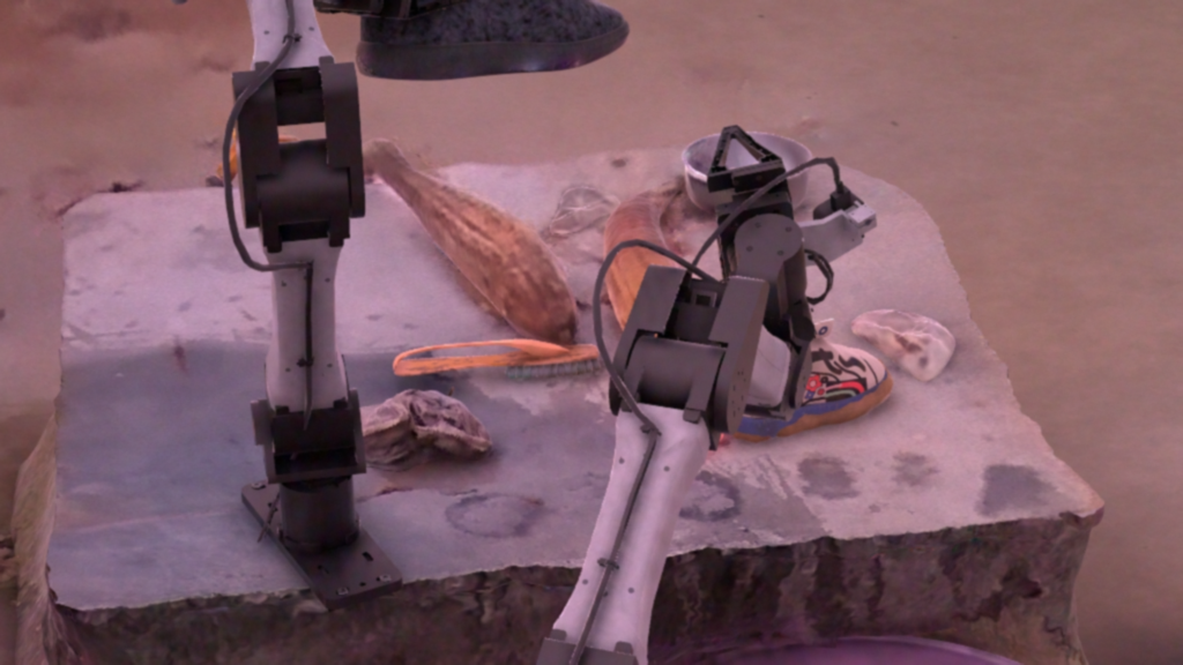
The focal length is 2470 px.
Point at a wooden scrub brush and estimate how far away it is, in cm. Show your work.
Location: (549, 357)
Edge pixels: (395, 359), (597, 359)
Size in pixels = 597 - 395 = 202 px
Real size ≈ 19.2 cm
Depth = focal length * real size / size in pixels = 2470 * 19.2 / 202 = 234.8 cm
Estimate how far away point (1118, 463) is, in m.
2.804
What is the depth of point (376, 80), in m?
3.868
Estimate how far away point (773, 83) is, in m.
3.823
